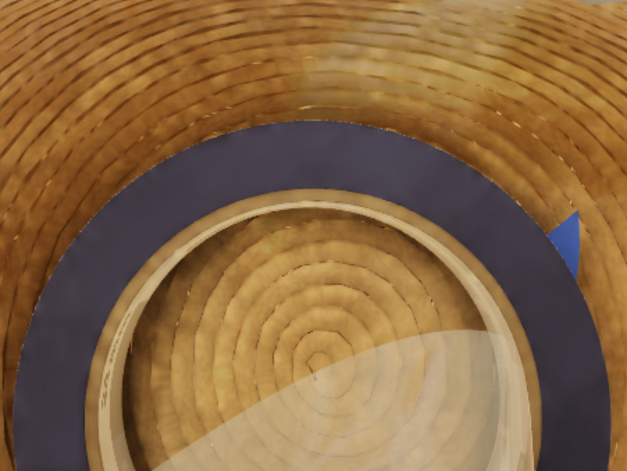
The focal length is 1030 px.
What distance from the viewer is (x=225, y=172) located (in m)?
0.190

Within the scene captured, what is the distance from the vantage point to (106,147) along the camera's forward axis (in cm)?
21.3

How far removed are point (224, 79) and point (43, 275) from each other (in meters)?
0.055

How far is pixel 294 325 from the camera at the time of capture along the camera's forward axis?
8.61 inches

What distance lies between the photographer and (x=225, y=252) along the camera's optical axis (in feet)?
0.719

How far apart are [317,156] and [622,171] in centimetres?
6.9

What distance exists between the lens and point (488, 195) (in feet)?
0.628

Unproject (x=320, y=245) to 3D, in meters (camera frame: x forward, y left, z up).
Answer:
(0.219, -0.001, -0.002)

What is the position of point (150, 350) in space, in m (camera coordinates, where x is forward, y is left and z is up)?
(0.219, 0.034, -0.024)

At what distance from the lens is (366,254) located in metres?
0.220

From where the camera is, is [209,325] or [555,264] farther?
[209,325]

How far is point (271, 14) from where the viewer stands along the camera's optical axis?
0.202 meters

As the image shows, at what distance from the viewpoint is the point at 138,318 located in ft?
0.702

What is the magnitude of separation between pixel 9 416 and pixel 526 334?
10.4cm

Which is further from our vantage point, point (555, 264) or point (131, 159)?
point (131, 159)

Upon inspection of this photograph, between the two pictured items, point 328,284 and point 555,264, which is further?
point 328,284
